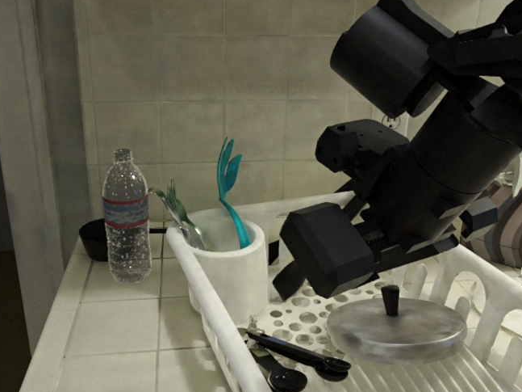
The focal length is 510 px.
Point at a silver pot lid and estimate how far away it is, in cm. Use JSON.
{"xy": [381, 339], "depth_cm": 52.8}
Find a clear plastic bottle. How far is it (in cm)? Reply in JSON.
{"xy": [129, 205], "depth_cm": 69.6}
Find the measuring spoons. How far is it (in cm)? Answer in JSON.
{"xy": [284, 380], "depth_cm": 51.4}
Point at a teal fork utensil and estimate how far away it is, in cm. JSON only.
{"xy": [223, 182], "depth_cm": 74.1}
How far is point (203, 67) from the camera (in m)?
0.858
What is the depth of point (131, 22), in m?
0.818
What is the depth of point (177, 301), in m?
0.709
